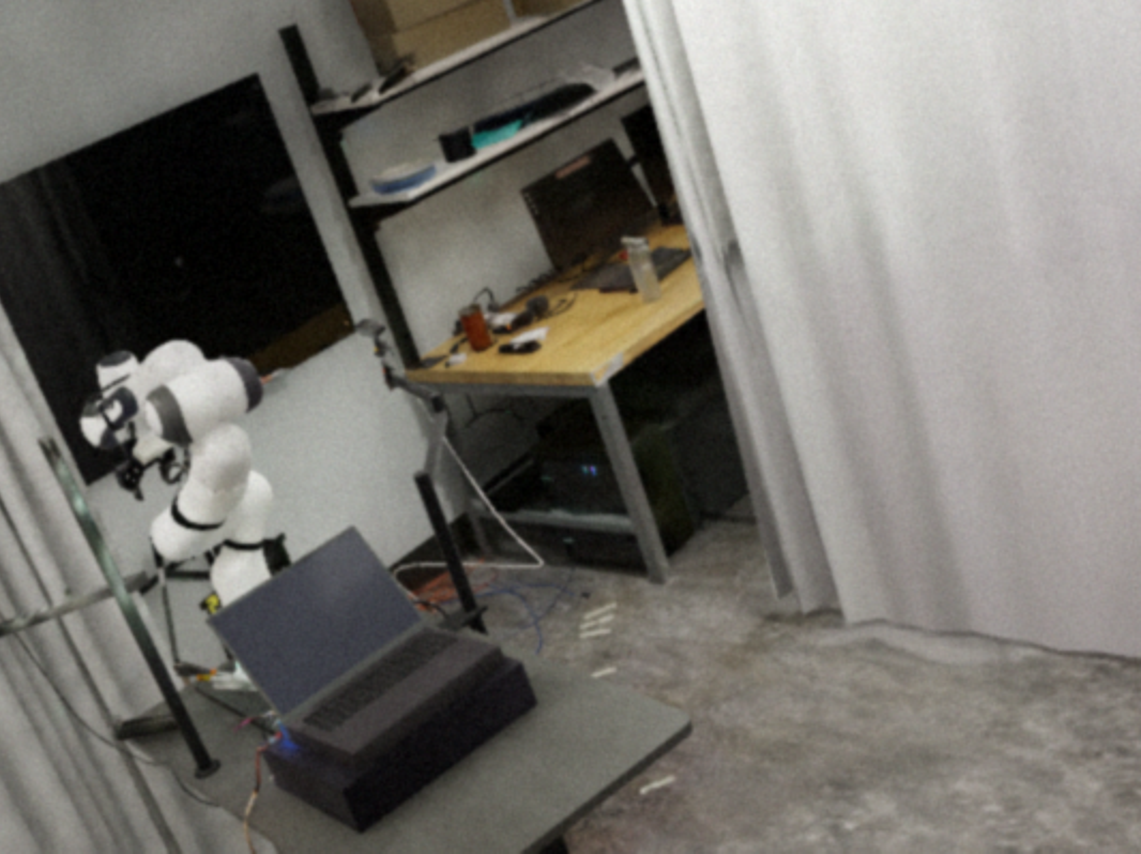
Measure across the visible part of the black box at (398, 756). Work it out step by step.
Real span ≈ 44.6 cm
Edges: (293, 795), (532, 708)
Span in pixels = √((532 - 293)² + (795 - 708)²) = 254 px
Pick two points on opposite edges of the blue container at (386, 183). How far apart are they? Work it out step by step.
Real span ≈ 22.3 cm
Edges: (372, 189), (436, 164)
Span in pixels = √((436 - 372)² + (189 - 164)²) = 69 px
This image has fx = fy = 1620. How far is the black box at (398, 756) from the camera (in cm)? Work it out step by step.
Distance from the camera = focal length · real span / span in pixels = 1620 · 44.6 / 254 = 284.5 cm
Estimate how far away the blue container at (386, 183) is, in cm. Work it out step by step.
Distance from the camera = focal length · real span / span in pixels = 1620 · 22.3 / 69 = 523.6 cm
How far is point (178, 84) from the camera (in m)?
5.003
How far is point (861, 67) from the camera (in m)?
3.874
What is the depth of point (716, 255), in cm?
448.7
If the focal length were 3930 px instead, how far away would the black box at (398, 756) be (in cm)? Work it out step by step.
Distance from the camera = focal length · real span / span in pixels = 3930 · 44.6 / 254 = 690.1 cm
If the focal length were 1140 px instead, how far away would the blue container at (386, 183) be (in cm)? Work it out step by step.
Distance from the camera = focal length · real span / span in pixels = 1140 · 22.3 / 69 = 368.4 cm
